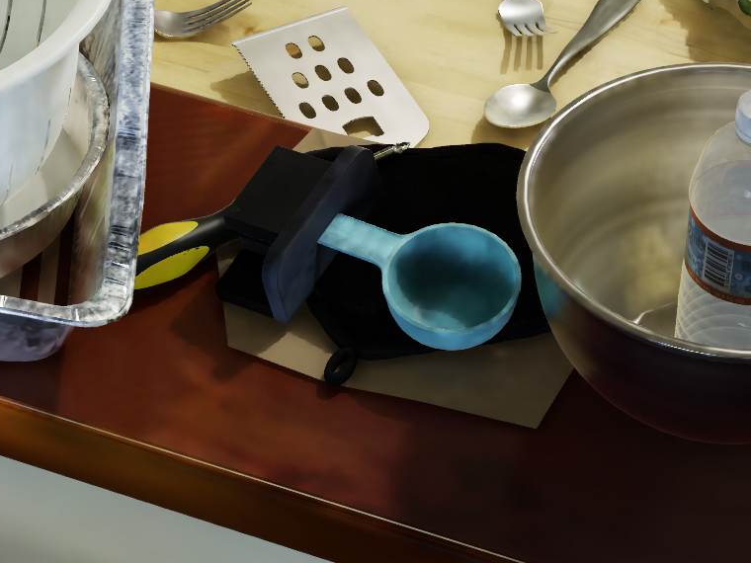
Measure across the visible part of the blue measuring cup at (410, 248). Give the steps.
Physical size ≈ 15.8 cm
Edges: (223, 218), (520, 267)
Apparent size = √((520 - 223)² + (267 - 218)²) = 301 px
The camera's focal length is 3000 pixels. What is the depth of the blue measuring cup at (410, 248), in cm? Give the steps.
Depth = focal length × physical size / apparent size = 3000 × 15.8 / 301 = 157.5 cm
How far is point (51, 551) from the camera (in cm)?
172.1
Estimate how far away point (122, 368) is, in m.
1.568
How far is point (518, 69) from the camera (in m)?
1.988
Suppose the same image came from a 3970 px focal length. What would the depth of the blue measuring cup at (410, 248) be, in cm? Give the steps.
Depth = focal length × physical size / apparent size = 3970 × 15.8 / 301 = 208.4 cm
